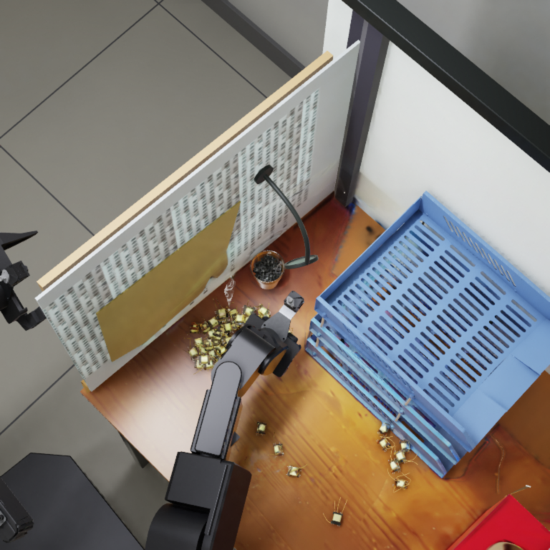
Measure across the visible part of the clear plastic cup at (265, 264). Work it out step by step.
True size: about 6.5 cm
Opposite edges: (258, 252), (277, 282)
Apparent size = sqrt((277 - 258)^2 + (282 - 252)^2) = 36 px
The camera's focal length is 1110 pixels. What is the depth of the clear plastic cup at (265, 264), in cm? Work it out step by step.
Distance from the camera = focal length * true size / apparent size = 1110 * 6.5 / 36 = 200.4 cm
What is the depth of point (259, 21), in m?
2.94
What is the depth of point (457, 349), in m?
1.76
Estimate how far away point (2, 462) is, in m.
2.66
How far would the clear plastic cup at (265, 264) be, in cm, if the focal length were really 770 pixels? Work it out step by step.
Distance from the camera = focal length * true size / apparent size = 770 * 6.5 / 36 = 139.0 cm
